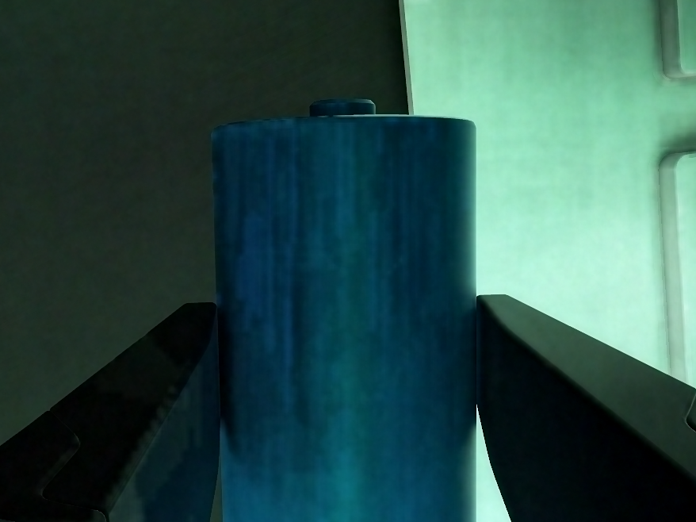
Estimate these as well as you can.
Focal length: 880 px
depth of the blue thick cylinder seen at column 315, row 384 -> 9.6 cm
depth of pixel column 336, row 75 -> 18.4 cm
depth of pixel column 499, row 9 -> 17.9 cm
